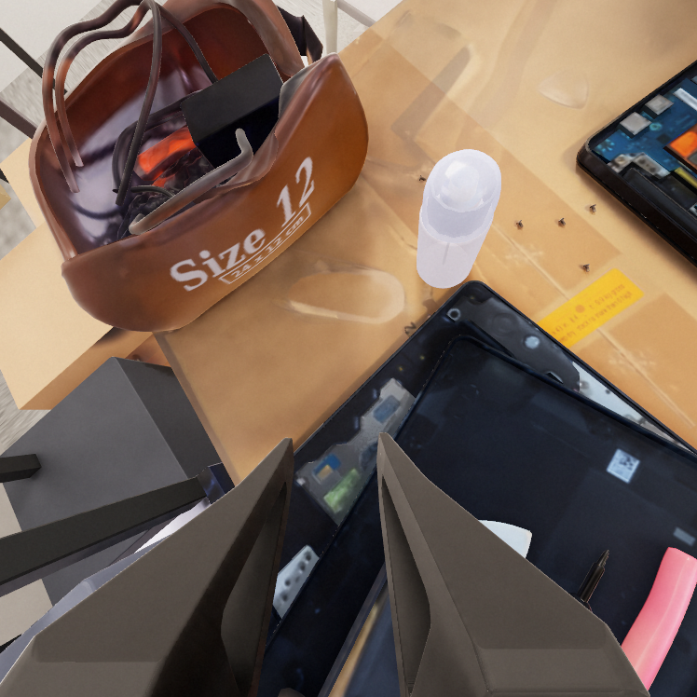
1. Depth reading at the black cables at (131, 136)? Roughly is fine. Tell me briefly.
Around 9 in.
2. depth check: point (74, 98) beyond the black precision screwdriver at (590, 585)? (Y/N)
Y
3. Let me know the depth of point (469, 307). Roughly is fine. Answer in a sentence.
That's 8 in.
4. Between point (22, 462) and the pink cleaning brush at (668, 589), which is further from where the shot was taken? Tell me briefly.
Farther: point (22, 462)
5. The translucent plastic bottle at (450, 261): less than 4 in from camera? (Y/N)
N
